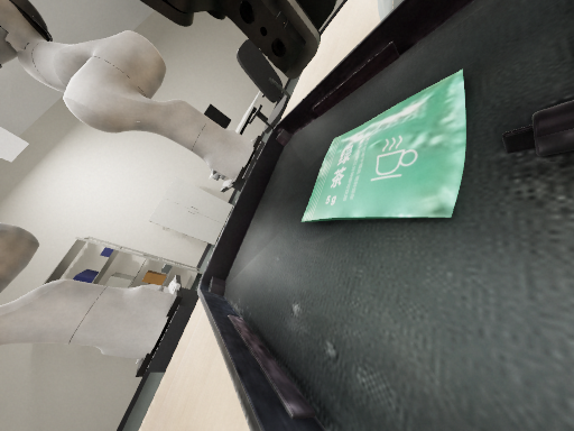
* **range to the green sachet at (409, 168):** 95 mm
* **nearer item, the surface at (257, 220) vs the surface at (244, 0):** The surface at (244, 0)
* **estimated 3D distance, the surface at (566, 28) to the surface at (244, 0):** 133 mm
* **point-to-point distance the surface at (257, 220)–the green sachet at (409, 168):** 190 mm
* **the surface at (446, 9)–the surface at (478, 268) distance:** 185 mm
